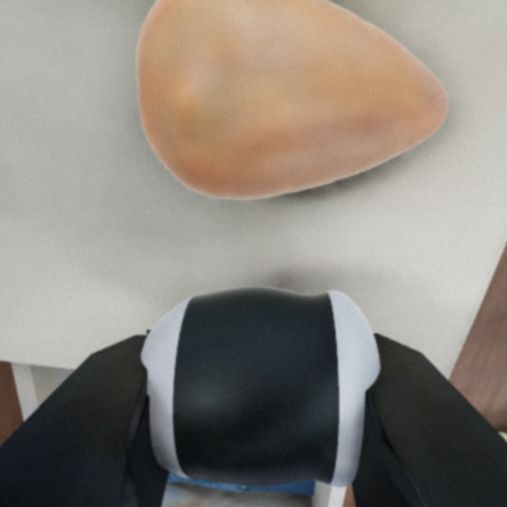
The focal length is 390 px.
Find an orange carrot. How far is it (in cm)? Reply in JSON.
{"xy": [219, 100], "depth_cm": 4.7}
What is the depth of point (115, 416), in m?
0.050
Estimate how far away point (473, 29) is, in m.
0.073
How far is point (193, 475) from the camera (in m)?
0.061
